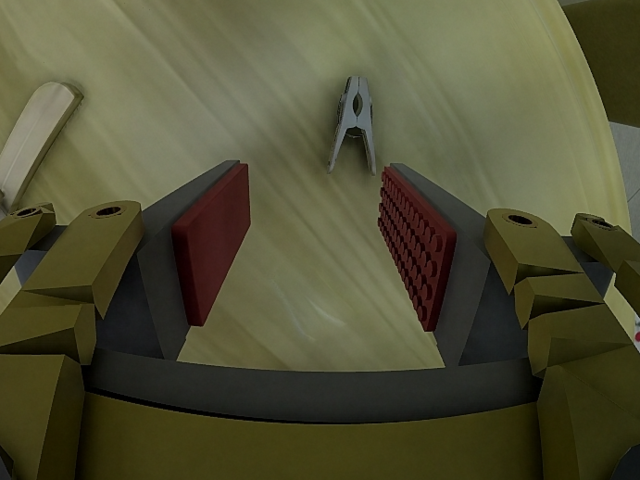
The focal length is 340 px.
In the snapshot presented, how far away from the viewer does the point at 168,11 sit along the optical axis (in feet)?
0.472

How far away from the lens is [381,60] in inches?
6.52

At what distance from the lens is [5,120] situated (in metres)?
0.153

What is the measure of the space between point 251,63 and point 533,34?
18.1cm

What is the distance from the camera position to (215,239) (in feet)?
0.231

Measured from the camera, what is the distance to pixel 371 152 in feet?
0.572

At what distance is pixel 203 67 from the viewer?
160 millimetres

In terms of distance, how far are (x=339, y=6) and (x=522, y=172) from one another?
15.7 cm

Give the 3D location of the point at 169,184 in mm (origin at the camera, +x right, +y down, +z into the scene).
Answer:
(-89, -33, 185)

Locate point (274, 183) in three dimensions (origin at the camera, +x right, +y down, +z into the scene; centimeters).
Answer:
(-2.6, -3.3, 19.0)

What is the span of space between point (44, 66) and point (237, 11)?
134mm

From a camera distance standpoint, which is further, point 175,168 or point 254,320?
point 254,320

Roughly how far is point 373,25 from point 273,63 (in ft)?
0.196

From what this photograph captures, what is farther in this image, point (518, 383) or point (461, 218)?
point (461, 218)

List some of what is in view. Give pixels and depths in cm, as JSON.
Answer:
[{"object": "wooden drying rack", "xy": [53, 111], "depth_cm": 14.7}, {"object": "grey clip", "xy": [345, 98], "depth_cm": 16.2}]

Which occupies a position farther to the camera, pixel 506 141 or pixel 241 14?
pixel 506 141

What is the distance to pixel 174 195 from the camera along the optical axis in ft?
0.220

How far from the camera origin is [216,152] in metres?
0.180
